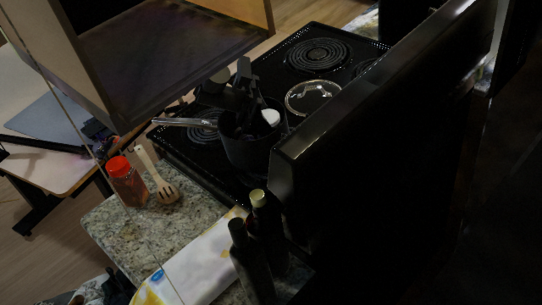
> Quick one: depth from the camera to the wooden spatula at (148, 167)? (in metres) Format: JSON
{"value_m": 1.29}
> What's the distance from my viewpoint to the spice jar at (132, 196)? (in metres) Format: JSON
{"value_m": 1.15}
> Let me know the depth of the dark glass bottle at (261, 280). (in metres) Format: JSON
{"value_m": 0.85}
